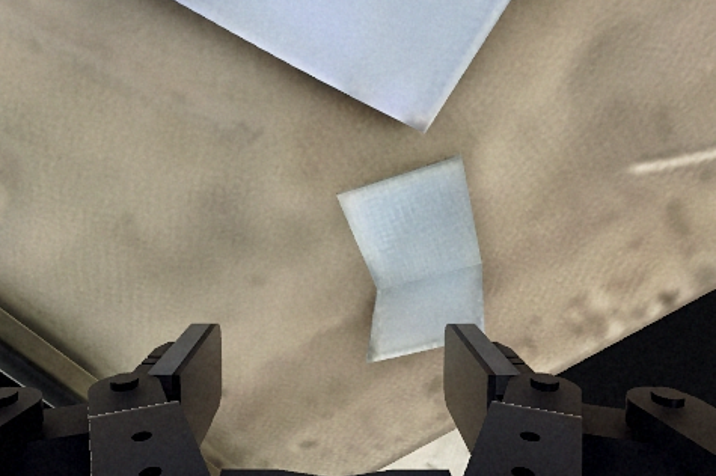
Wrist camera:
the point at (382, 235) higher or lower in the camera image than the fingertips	higher
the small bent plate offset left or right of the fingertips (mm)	right: 37
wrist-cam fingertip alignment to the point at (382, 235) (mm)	right: 16, then up: 28
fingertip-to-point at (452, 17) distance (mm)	93
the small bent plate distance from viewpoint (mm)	180
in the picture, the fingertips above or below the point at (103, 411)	above
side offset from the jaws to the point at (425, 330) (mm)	right: 30
